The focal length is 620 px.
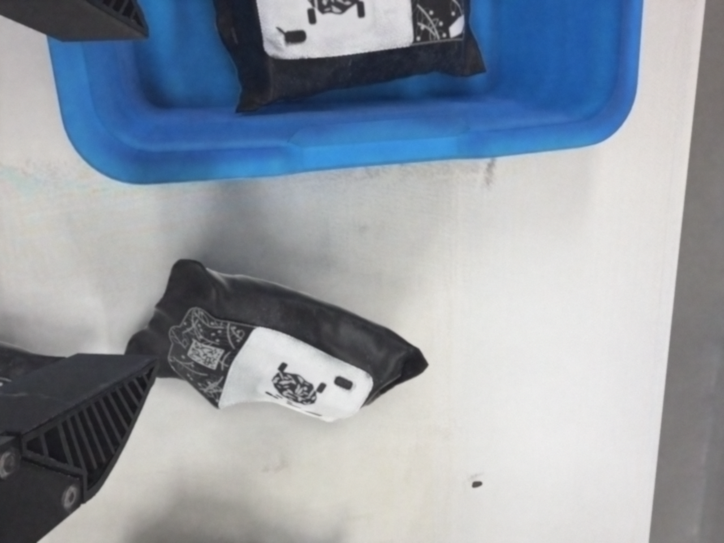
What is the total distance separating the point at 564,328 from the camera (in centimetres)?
38.6

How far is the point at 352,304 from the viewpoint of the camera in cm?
33.8

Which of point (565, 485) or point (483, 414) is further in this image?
point (565, 485)

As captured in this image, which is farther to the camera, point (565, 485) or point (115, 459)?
point (565, 485)

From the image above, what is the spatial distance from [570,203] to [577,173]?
18 mm

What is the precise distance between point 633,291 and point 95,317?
31.9cm

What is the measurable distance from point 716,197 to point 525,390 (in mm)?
1218

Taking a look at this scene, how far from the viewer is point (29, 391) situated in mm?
145

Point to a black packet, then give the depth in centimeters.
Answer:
(332, 356), 28.7 centimeters

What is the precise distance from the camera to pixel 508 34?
1.051 ft

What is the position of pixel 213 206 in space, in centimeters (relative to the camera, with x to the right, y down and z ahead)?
(-7.4, -3.2, 30.5)

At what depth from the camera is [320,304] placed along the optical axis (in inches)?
11.07

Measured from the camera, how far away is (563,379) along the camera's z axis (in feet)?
1.29

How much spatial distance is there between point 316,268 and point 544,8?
0.563 feet

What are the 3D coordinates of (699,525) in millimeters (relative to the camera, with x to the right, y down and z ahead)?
(869, 652, 1582)

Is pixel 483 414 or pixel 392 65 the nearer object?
pixel 392 65

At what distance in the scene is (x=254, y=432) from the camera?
0.34 meters

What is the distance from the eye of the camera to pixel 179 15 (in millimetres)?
280
